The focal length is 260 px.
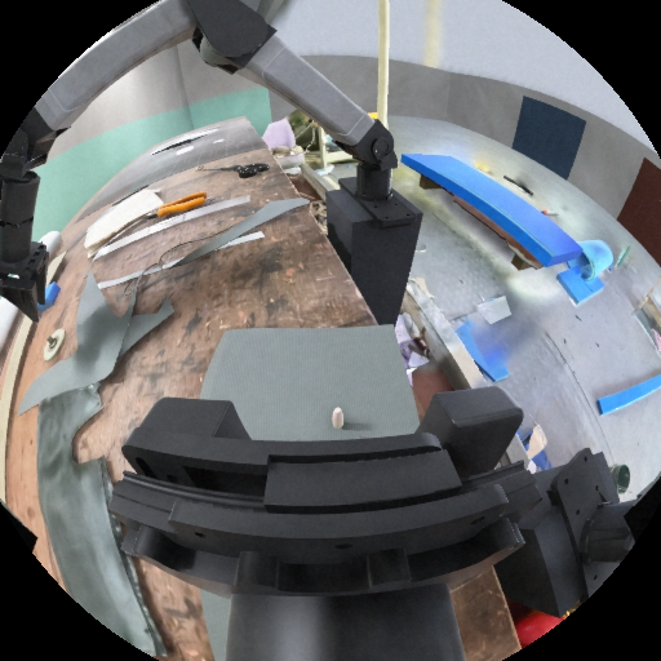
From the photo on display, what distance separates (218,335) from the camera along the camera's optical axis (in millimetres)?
262

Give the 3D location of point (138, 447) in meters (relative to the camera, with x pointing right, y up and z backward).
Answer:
(-0.034, -0.021, -0.033)

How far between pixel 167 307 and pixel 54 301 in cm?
40.6

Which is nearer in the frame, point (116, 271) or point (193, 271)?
point (193, 271)

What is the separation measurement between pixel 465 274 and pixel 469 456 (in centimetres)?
179.4

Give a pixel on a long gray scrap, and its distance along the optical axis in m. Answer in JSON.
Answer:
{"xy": [267, 214], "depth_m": 0.402}

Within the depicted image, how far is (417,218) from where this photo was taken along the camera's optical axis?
41.5 centimetres

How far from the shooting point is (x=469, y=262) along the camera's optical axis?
1.625m

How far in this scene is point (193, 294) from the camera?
30.1cm

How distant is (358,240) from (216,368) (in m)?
0.311

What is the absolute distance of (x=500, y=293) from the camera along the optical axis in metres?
1.445

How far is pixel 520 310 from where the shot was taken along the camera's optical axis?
4.456 feet

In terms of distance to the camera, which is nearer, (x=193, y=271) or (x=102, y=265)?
(x=193, y=271)

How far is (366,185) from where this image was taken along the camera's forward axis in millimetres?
388

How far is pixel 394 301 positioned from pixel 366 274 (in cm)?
13.8

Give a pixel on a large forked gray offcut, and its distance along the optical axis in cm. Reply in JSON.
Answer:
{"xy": [98, 323], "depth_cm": 27.9}

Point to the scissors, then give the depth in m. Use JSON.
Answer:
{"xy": [251, 168], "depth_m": 0.543}

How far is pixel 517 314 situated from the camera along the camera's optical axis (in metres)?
1.341

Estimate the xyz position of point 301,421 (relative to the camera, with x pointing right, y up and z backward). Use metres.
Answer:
(-0.024, -0.076, -0.204)

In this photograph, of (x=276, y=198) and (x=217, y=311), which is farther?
(x=276, y=198)

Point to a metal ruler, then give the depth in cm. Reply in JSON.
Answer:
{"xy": [236, 200], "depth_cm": 44.8}
